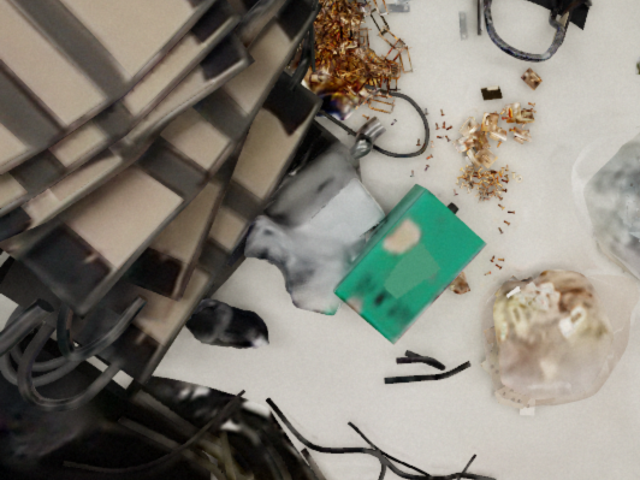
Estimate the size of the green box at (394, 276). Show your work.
Actual size ≈ 17.6 cm
Edge pixels: (359, 315), (457, 207)
Size in the image = √((457 − 359)² + (315 − 207)²) = 146 px
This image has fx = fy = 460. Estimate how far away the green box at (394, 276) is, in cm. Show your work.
Depth = focal length × actual size / size in the image = 460 × 17.6 / 146 = 55.5 cm
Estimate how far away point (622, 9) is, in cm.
60.8
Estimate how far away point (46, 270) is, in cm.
41.3
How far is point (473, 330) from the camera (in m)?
0.63
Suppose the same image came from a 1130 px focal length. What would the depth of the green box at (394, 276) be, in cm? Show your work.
Depth = focal length × actual size / size in the image = 1130 × 17.6 / 146 = 136.2 cm
